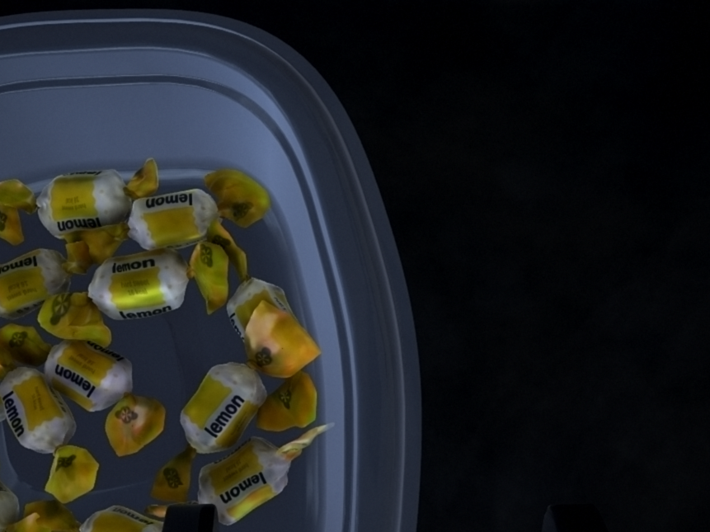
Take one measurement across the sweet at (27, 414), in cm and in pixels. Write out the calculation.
Actual size: about 1.6 cm
Opposite edges: (9, 426), (59, 394)
Size in pixels = sqrt((59 - 9)^2 + (426 - 394)^2) = 59 px
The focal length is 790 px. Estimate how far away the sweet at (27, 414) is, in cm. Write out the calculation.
Depth = focal length * actual size / size in pixels = 790 * 1.6 / 59 = 21.4 cm
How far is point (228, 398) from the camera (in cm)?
20.5
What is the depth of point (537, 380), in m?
0.210
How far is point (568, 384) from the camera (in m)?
0.209
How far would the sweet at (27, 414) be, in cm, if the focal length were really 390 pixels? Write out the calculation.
Depth = focal length * actual size / size in pixels = 390 * 1.6 / 59 = 10.6 cm
